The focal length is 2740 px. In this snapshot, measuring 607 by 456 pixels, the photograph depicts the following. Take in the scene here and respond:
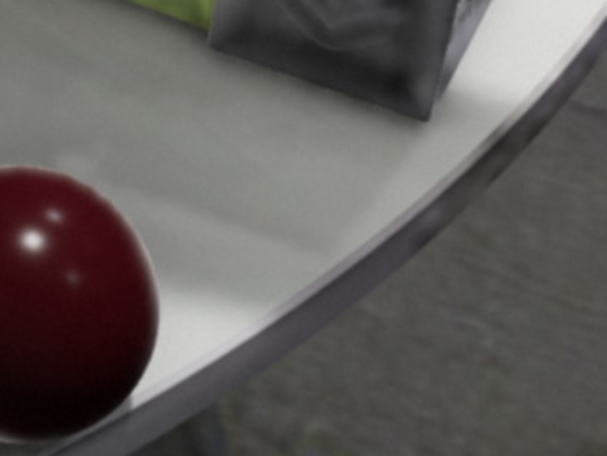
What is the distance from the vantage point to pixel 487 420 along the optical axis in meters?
1.556

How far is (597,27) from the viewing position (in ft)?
2.136

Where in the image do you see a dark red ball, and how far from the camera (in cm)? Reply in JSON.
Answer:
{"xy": [0, 311], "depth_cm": 50.3}

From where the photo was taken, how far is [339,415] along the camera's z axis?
1.543m

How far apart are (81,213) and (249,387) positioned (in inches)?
40.86

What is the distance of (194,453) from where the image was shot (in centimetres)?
150.8

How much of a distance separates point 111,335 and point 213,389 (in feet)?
0.189

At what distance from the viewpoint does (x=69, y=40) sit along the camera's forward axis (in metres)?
0.623

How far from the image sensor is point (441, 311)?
1613 millimetres

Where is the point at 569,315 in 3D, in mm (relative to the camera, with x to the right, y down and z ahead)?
(157, 51, 1625)

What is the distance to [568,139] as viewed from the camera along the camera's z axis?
1737 mm

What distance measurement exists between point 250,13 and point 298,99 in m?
0.022

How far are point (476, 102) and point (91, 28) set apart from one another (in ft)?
0.293

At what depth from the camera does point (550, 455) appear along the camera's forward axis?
1544mm

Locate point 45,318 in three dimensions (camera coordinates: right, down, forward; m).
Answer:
(-0.048, 0.017, 0.504)
